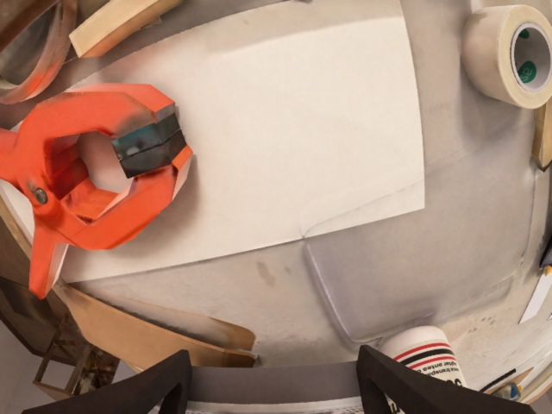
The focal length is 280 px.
how far away is the orange spring clamp at (x=80, y=212) from the wooden block at (x=94, y=33)
Reply in plain English.
The distance is about 2.8 inches.
Tell me the distance between the small white tape roll at (x=517, y=66) and pixel (x=188, y=368). Reply in plain English.
Close to 7.7 inches.
Check whether the distance from the camera to the wooden block at (x=94, y=33) is below 5 inches.
Yes
What is the depth value of pixel (x=282, y=222)? Reply in plain English.
Around 5.0 inches.
Does the small white tape roll at (x=517, y=66) appear closer to the camera than pixel (x=497, y=16) in this picture?
No
Can you tell how far pixel (x=188, y=368) is from the camera? Reply in plain English.
About 4.0 inches.
What's the straight distance from pixel (x=364, y=405) over to pixel (x=190, y=241)? Reply in plain English.
roughly 4.2 inches
In this picture, how far from the camera is the orange spring clamp at (x=80, y=212)? Reply in plain English.
Around 3.9 inches.
